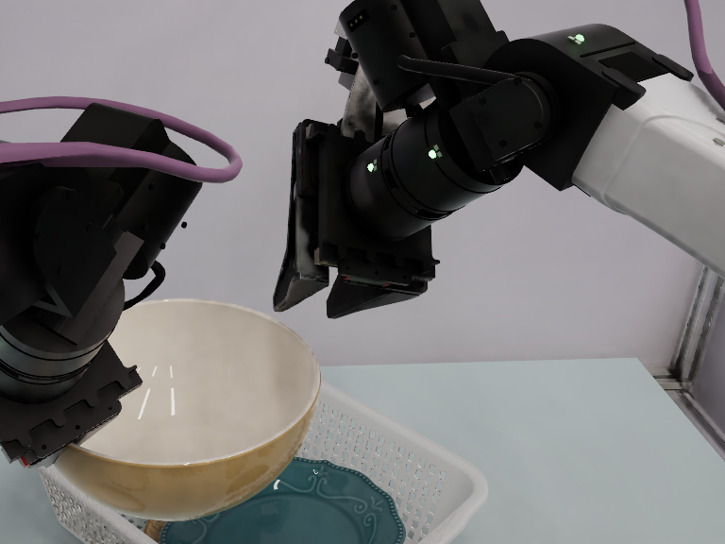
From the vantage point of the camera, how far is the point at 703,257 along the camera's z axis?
1.436ft

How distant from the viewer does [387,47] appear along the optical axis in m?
0.514

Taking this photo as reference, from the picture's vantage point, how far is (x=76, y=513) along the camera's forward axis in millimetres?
818

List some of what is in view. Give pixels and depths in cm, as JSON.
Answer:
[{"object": "white plastic basket", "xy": [456, 495], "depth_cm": 84.9}]

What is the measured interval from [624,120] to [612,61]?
0.109 ft

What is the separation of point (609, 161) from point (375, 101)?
20.7 centimetres

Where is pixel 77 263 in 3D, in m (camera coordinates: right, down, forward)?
(-0.114, -0.003, 0.397)

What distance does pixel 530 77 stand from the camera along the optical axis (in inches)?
17.60

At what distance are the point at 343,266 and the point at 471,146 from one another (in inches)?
5.29

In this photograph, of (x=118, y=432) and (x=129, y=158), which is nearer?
(x=129, y=158)

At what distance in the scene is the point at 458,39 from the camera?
49.6 centimetres

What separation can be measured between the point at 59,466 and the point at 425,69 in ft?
1.038

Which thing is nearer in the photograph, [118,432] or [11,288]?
[11,288]

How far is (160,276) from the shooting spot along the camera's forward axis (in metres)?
0.496

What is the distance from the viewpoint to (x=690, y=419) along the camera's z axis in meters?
1.170

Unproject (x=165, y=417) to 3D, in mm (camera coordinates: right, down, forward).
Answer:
(-142, 105, 711)

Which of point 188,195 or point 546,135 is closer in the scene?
point 546,135

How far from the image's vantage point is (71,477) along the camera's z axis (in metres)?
0.585
